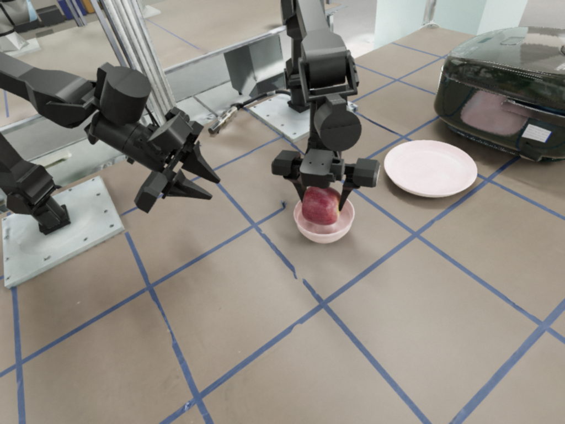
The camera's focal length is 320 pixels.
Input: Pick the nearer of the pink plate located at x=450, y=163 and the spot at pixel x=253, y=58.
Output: The pink plate located at x=450, y=163
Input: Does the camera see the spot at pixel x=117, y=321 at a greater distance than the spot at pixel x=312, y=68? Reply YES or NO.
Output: YES
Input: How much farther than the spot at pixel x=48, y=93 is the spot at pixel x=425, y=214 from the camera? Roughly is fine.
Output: Roughly 22cm
